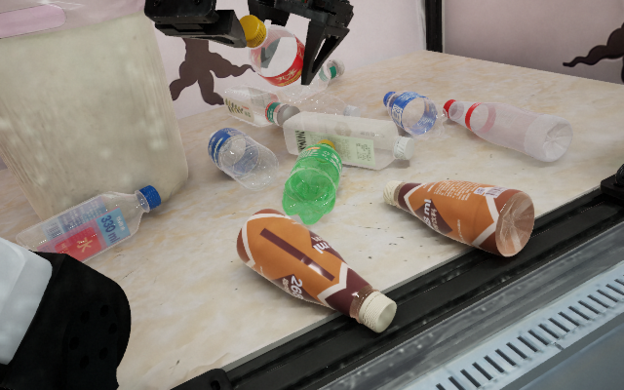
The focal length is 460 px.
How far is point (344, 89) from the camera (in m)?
0.978
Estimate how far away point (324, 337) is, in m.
0.389
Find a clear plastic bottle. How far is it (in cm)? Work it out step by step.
Pixel: (238, 151)
Endpoints: (230, 175), (256, 141)
Apparent span = sqrt((256 - 230)^2 + (175 - 141)^2) = 43 px
Actual span ≈ 5.8 cm
Distance = focal length * actual span / apparent span = 460 * 5.8 / 43 = 62.0 cm
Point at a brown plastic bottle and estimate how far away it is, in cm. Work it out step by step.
Pixel: (450, 206)
Endpoints: (391, 193), (533, 228)
Apparent span = sqrt((533 - 391)^2 + (228 - 193)^2) = 146 px
Actual span ≈ 14.9 cm
Distance = focal length * actual span / apparent span = 460 * 14.9 / 146 = 46.9 cm
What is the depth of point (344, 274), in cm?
38.3
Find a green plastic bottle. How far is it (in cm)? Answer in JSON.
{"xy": [302, 192], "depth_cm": 50.8}
